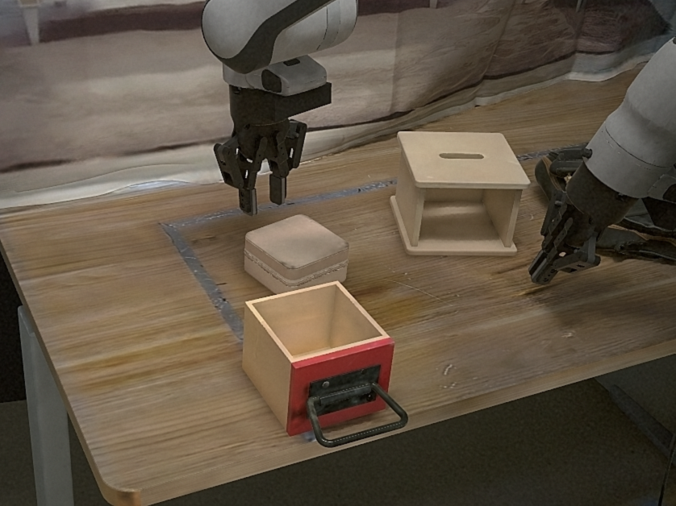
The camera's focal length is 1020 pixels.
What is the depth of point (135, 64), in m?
1.417
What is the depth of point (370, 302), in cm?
124.8
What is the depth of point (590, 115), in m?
1.765
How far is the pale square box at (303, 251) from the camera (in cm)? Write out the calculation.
True size: about 13.3 cm
Edges: (244, 262), (348, 243)
Size in the image = sqrt((348 - 244)^2 + (262 - 243)^2) = 106 px
Distance from the camera = focal length * true size / size in the image = 1020 * 13.3 / 106 = 128.0 cm
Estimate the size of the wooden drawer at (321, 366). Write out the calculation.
True size: about 15.9 cm
Edges: (253, 382), (393, 350)
Size in the image = sqrt((393 - 253)^2 + (382 - 350)^2) = 144 px
